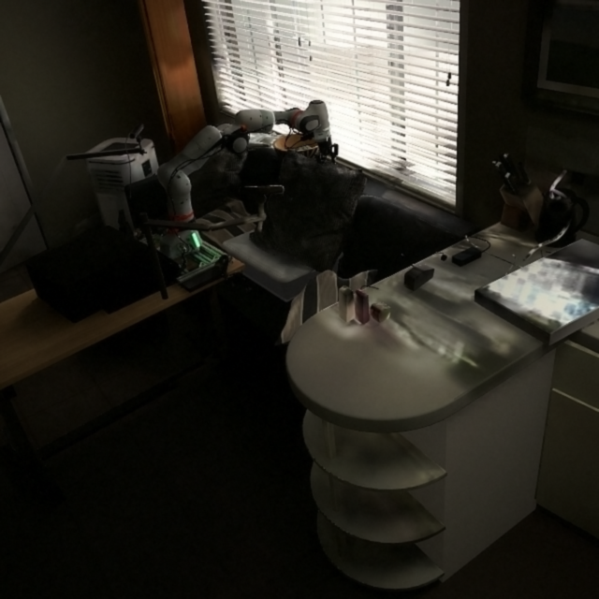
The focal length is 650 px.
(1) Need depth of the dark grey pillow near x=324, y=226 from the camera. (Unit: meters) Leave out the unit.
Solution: 3.19
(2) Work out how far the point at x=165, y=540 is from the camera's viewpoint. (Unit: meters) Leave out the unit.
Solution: 2.69
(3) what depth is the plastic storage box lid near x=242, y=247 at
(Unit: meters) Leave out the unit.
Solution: 3.46
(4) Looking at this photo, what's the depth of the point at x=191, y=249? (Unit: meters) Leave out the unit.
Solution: 3.08
